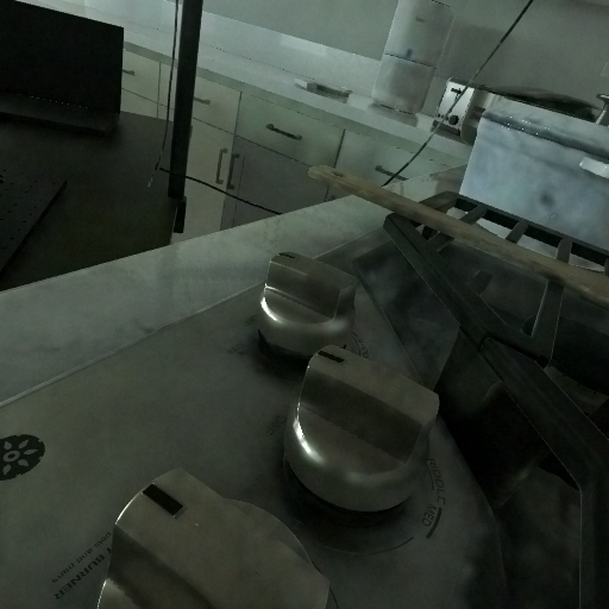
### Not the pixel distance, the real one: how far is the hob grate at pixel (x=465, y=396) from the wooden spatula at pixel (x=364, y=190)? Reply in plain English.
Straight-line distance, the hob grate at pixel (x=465, y=396) to the wooden spatula at pixel (x=364, y=190): 16.5 cm.

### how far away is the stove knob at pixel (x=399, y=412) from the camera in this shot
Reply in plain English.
In camera coordinates, the stove knob at pixel (x=399, y=412) has a depth of 10.9 cm.

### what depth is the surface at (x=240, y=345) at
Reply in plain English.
In this image, the depth of the surface at (x=240, y=345) is roughly 18.7 cm.

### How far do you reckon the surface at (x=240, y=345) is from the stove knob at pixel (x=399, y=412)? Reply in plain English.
As the crow flies, the surface at (x=240, y=345) to the stove knob at pixel (x=399, y=412) is 9.4 cm.

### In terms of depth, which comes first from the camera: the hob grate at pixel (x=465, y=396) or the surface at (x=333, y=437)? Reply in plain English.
In this photo, of the hob grate at pixel (x=465, y=396) and the surface at (x=333, y=437), the one closer to the camera is the surface at (x=333, y=437).

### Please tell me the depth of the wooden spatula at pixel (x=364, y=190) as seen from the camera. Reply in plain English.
Measured from the camera, the wooden spatula at pixel (x=364, y=190) is 29.0 cm away.

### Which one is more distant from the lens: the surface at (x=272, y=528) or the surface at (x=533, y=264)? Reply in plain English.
Of the surface at (x=272, y=528) and the surface at (x=533, y=264), the more remote from the camera is the surface at (x=533, y=264).

